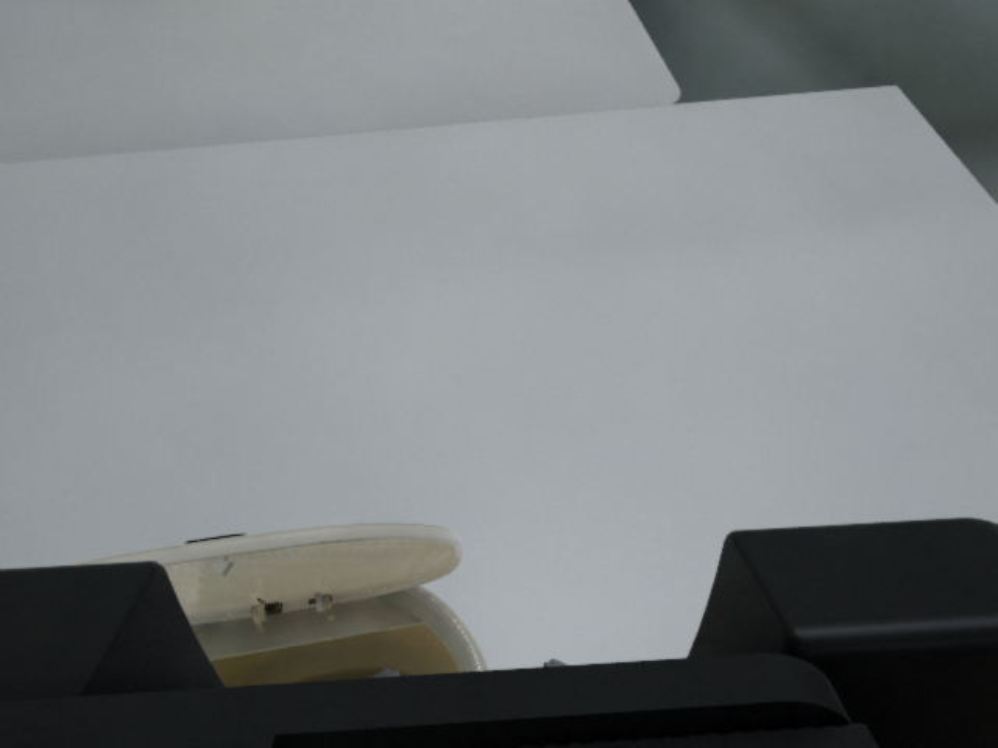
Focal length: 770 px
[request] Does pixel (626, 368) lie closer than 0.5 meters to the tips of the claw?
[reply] Yes.
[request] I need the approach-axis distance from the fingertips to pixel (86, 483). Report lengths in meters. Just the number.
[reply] 0.265
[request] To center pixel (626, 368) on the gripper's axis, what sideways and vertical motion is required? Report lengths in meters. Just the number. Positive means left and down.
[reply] [-0.110, 0.108]
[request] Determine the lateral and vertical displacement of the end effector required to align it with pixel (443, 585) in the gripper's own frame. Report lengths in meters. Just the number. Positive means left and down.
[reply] [0.012, 0.169]
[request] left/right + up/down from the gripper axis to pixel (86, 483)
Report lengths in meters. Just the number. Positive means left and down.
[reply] [0.215, 0.135]
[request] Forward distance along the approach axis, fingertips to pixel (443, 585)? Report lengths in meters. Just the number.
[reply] 0.208
